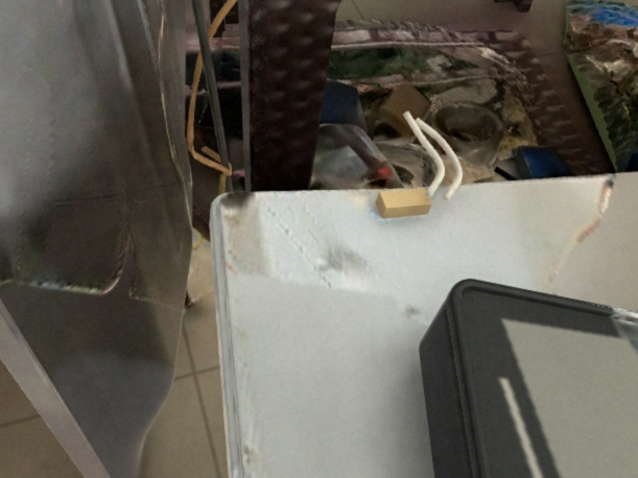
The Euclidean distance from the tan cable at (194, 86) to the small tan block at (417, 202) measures 317 millimeters.
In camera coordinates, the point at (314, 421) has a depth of 190 millimeters.
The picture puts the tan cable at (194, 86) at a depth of 515 millimeters.
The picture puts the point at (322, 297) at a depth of 217 millimeters.
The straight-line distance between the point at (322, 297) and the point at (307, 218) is 32 millimeters.
